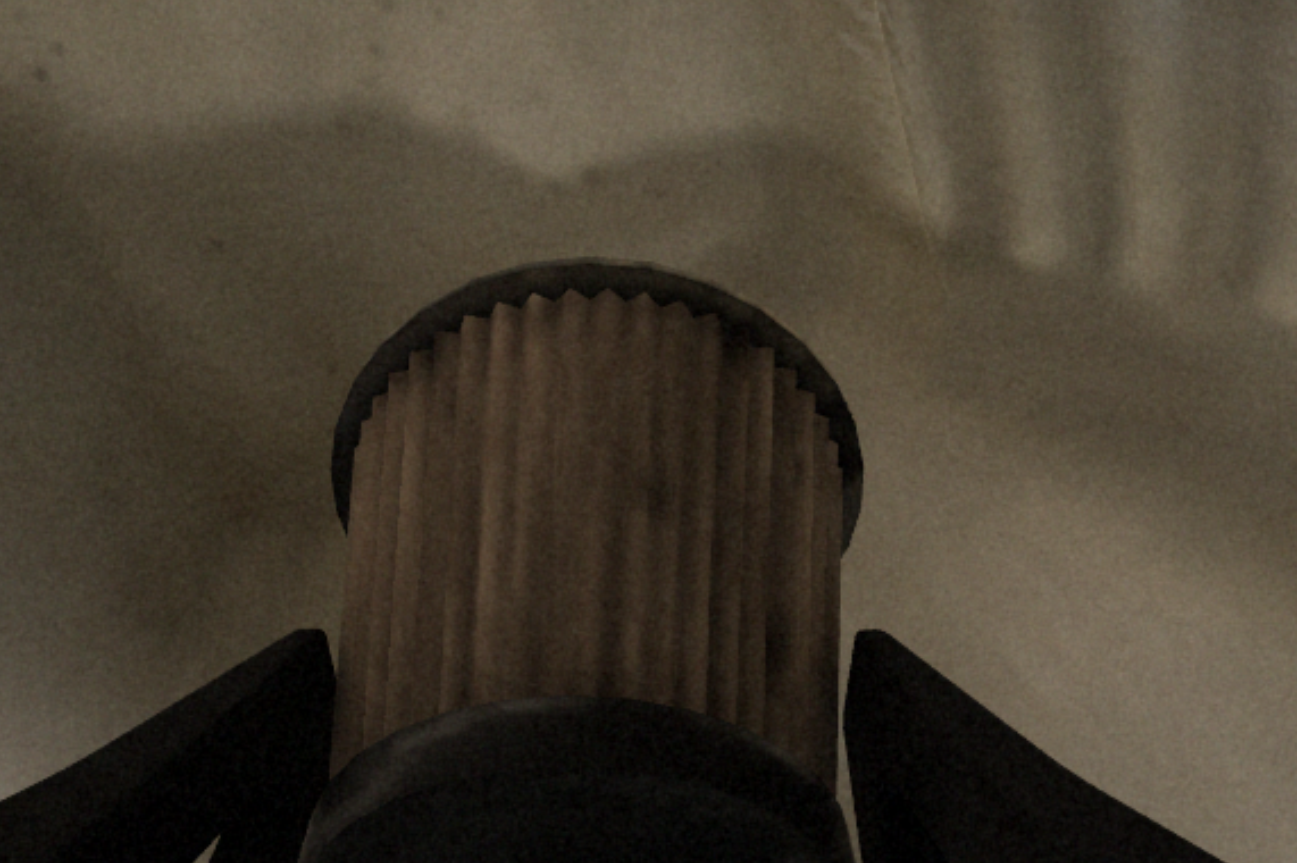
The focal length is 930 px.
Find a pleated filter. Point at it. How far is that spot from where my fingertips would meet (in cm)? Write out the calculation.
Where the fingertips would meet: pixel (591, 674), depth ≈ 10.3 cm
Pleated filter: pixel (598, 714), depth ≈ 6.9 cm
Forward = object depth − fingertip depth = 6.9 − 10.3 = -3.4 cm
Right of the fingertips ≈ 0.2 cm
Down from the fingertips ≈ -0.4 cm
Total distance = √(forward² + right² + down²) = √((-3.4)² + 0.2² + (-0.4)²) = 3.4 cm
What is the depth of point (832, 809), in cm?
7.6
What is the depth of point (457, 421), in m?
0.096
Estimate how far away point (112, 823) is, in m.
0.061
